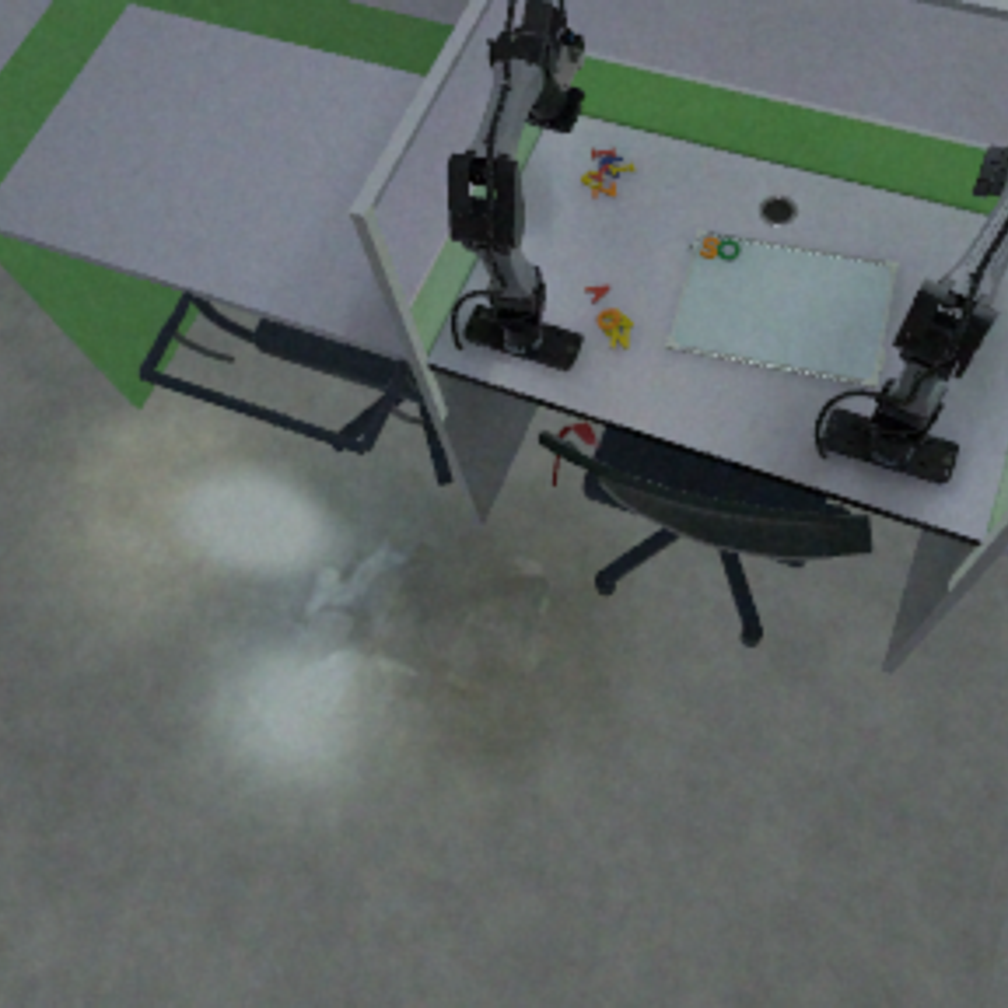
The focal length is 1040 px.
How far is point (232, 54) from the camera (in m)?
2.102
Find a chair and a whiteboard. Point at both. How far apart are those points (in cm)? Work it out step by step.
Chair: at (768, 516), depth ~ 155.1 cm
Whiteboard: at (792, 320), depth ~ 174.0 cm
Offset in the image plane ~ 33.7 cm
Depth offset = 174.0 - 155.1 = 18.9 cm
Distance = sqrt(offset in the image plane**2 + depth offset**2) = sqrt(33.7**2 + 18.9**2) = 38.6 cm
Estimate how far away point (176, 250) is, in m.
1.920
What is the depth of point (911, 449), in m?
1.596
